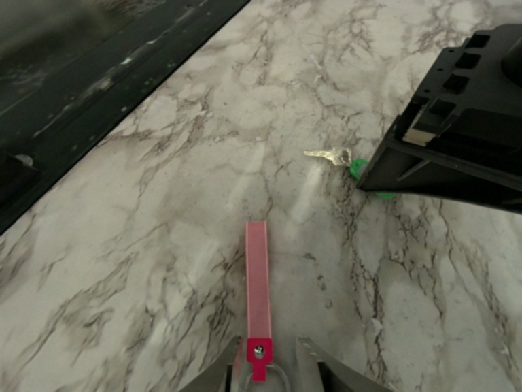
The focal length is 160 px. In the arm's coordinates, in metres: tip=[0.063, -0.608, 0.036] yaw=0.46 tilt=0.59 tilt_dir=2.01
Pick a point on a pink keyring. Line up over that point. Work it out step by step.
Pink keyring: at (257, 342)
Spot straight below the gripper: (270, 321)
Error right in the picture ≈ -0.009 m
Error up in the picture ≈ -0.012 m
Picture right, in the arm's axes = (cos(yaw), sin(yaw)) = (cos(0.46), sin(0.46)) = (0.896, 0.444)
Picture up, in the arm's axes = (-sin(yaw), cos(yaw)) = (-0.444, 0.896)
Move = error right × picture right + error up × picture up = -0.009 × (0.896, 0.444) + (-0.012) × (-0.444, 0.896) = (-0.003, -0.015) m
New position = tip + move = (0.063, -0.608) + (-0.003, -0.015) = (0.060, -0.623) m
Length of the move = √((-0.003)² + (-0.015)²) = 0.015 m
Lined up to begin with (within 0.02 m)? 0.015 < 0.02, so yes
